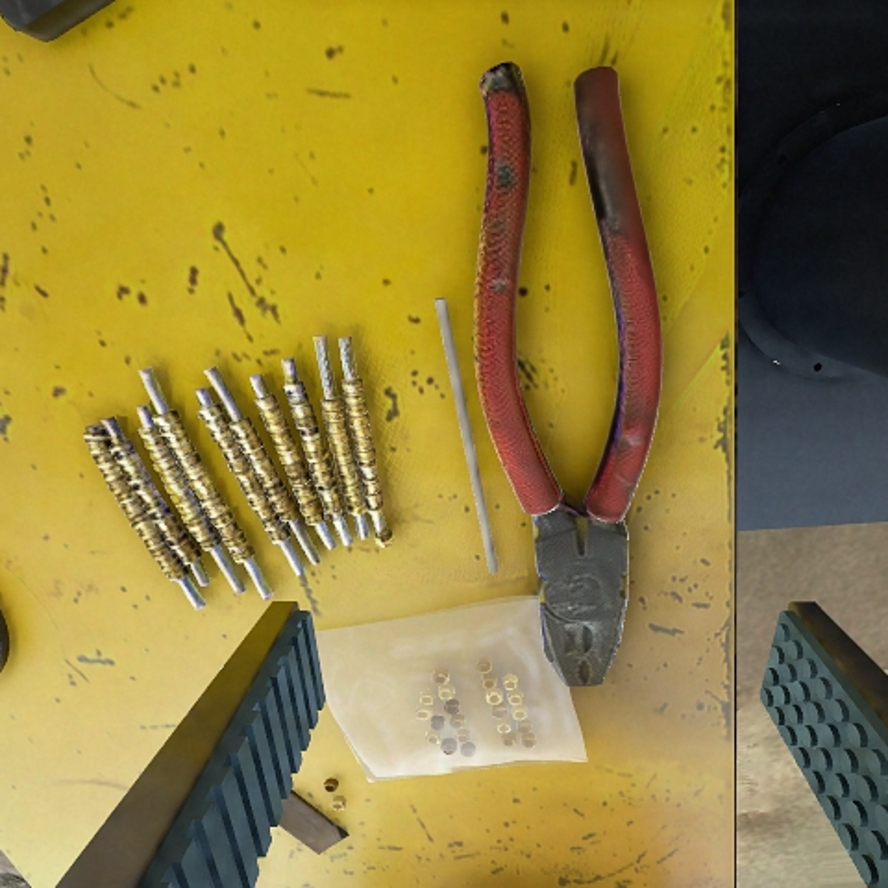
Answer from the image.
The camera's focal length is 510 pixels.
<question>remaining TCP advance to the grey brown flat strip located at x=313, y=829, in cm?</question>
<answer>Still 6.5 centimeters.</answer>
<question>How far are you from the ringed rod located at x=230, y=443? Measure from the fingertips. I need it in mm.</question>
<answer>Distance is 114 millimeters.</answer>
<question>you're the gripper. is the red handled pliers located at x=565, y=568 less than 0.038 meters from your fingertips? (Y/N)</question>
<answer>N.</answer>
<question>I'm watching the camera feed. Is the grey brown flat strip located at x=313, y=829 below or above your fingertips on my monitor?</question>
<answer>In the image, the grey brown flat strip located at x=313, y=829 is below the fingertips.</answer>
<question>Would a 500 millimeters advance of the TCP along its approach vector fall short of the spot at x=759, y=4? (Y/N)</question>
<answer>N.</answer>
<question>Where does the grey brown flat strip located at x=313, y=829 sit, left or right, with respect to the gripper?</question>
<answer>Looks like left.</answer>
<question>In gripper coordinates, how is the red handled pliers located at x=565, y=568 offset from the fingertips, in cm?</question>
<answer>Go 1.4 centimeters right, 2.9 centimeters down and 5.5 centimeters forward.</answer>
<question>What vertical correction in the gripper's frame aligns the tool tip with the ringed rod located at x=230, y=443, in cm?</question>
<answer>In gripper coordinates, the vertical correction needed to align with the ringed rod located at x=230, y=443 is 1.4 centimeters up.</answer>
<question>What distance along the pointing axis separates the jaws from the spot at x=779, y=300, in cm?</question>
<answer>26.7 centimeters.</answer>
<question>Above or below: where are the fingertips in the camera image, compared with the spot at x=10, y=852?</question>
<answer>The fingertips appear above the spot at x=10, y=852 in the camera image.</answer>
